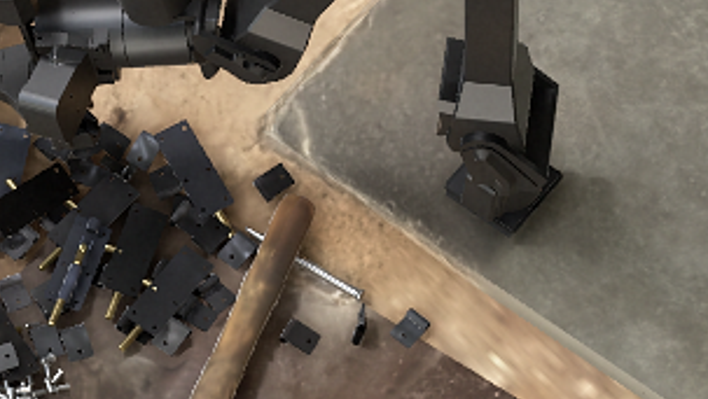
Find the distance between the black metal hardware at pixel (26, 201) and the camera.
a) 4.38 m b) 18.56 m c) 38.21 m d) 9.01 m
Answer:
a) 4.38 m
Find the distance between the black barrel bolt at pixel (132, 267) and the camera.
a) 16.73 m b) 8.55 m c) 4.37 m d) 32.74 m
Answer:
c) 4.37 m
Find the distance between the surface at (153, 250) and the camera.
a) 6.57 m b) 4.38 m c) 9.85 m
Answer:
b) 4.38 m
Find the distance between the surface at (302, 346) and the camera.
a) 4.35 m b) 19.09 m c) 39.98 m d) 9.11 m
Answer:
a) 4.35 m
Find the distance between the surface at (87, 222) and the camera.
a) 13.37 m b) 4.38 m c) 7.66 m
Answer:
b) 4.38 m
Find the distance between the surface at (157, 5) and the camera.
a) 4.20 m b) 2.85 m c) 1.93 m d) 6.20 m
Answer:
a) 4.20 m
Measure the black metal hardware at pixel (26, 201) to the surface at (78, 117), straight line.
a) 0.13 m b) 0.09 m
Answer:
a) 0.13 m
